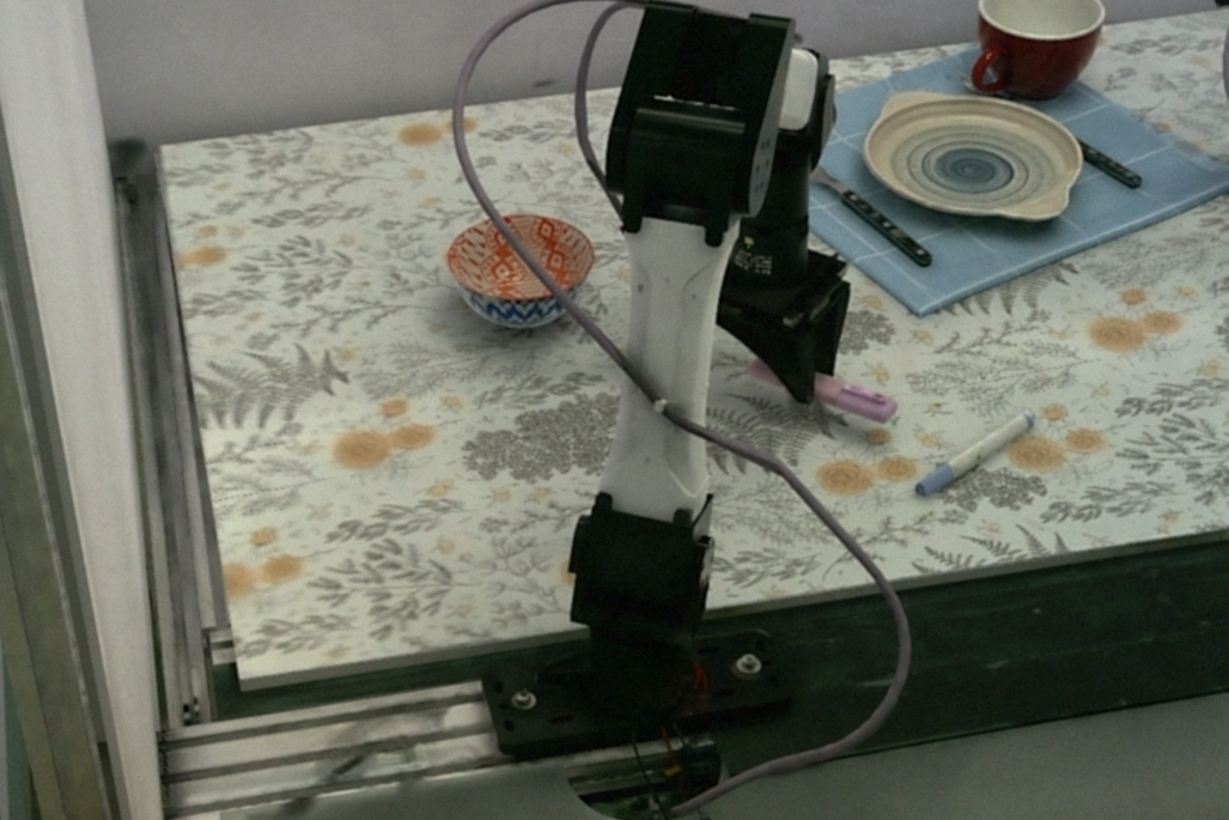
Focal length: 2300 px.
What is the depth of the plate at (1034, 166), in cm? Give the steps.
Real size ≈ 18.8 cm
Edge pixels: (863, 141), (1081, 168)
Size in pixels = sqrt((1081 - 863)^2 + (168 - 141)^2) = 220 px
Distance = focal length * real size / size in pixels = 2300 * 18.8 / 220 = 196.5 cm
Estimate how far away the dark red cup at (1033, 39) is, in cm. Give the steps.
Real size ≈ 10.5 cm
Edge pixels: (977, 31), (1095, 48)
Size in pixels = sqrt((1095 - 977)^2 + (48 - 31)^2) = 119 px
Distance = focal length * real size / size in pixels = 2300 * 10.5 / 119 = 202.9 cm
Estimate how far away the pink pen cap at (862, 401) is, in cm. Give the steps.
Real size ≈ 4.4 cm
Edge pixels: (839, 394), (895, 413)
Size in pixels = sqrt((895 - 839)^2 + (413 - 394)^2) = 59 px
Distance = focal length * real size / size in pixels = 2300 * 4.4 / 59 = 171.5 cm
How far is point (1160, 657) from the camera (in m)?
1.554
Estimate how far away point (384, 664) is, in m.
1.586
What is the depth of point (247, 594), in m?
1.637
